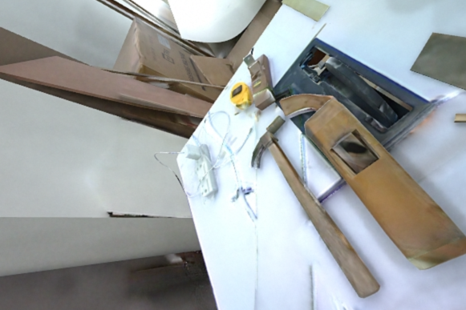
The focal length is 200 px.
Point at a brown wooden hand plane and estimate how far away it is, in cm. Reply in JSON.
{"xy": [382, 185], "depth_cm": 22.7}
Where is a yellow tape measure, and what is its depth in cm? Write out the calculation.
Location: (241, 101)
Opposite edges: (233, 104), (250, 87)
Size in pixels = √((250 − 233)² + (104 − 87)²) = 24 px
Real size ≈ 5.8 cm
Distance = focal length × real size / size in pixels = 200 × 5.8 / 24 = 48.3 cm
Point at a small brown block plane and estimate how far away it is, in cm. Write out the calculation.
Location: (262, 67)
Opposite edges: (251, 83), (271, 78)
Size in pixels = √((271 − 251)² + (83 − 78)²) = 21 px
Real size ≈ 4.8 cm
Distance = focal length × real size / size in pixels = 200 × 4.8 / 21 = 45.7 cm
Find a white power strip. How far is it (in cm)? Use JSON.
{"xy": [210, 187], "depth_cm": 50.0}
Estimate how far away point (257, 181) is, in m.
0.425
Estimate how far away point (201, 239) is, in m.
0.512
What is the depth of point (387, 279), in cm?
24.8
